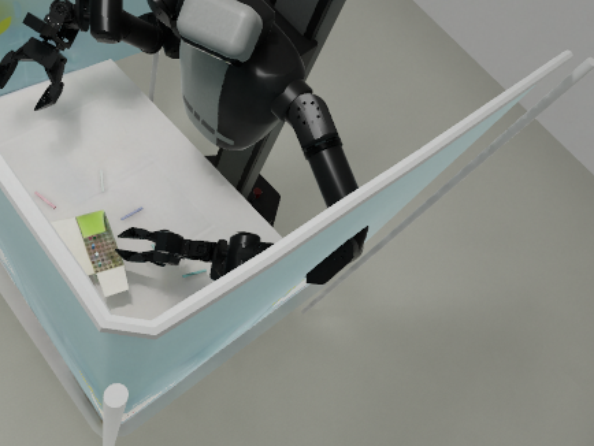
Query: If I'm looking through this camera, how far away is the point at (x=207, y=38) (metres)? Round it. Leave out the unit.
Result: 1.1
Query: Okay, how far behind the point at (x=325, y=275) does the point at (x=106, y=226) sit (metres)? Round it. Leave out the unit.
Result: 0.3
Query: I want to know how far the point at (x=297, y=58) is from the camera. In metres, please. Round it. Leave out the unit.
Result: 1.2
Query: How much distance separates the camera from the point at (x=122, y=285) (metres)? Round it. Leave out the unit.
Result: 1.4
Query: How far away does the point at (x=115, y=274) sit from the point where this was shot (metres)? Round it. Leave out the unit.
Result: 1.4
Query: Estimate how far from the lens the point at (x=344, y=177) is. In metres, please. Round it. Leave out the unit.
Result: 1.2
